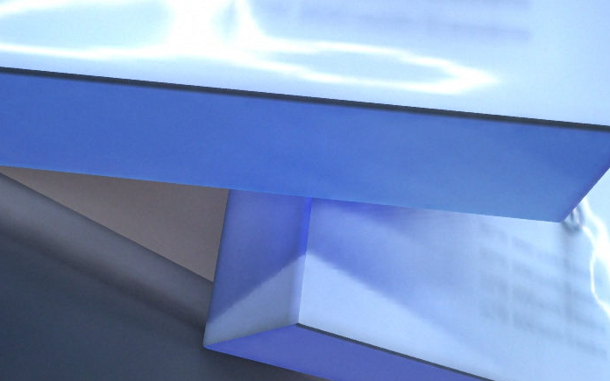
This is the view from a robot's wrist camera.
So which is further, the point at column 323, row 299 or the point at column 569, row 296?
=> the point at column 569, row 296
Can you tell how far the point at column 19, row 112 is from the camera? (in inches)
=> about 3.8 inches
What's nearer the camera in this picture, the point at column 492, row 326 or the point at column 577, row 270?
=> the point at column 492, row 326
I'd like the distance from the camera to the point at column 589, row 264. (in inches)
=> about 6.0 inches
the point at column 554, row 342 further than 8.8 inches from cam
Reply YES or NO.
=> NO
The point at column 589, row 264 and the point at column 19, row 112: distance? (in inches)
=> about 4.5 inches
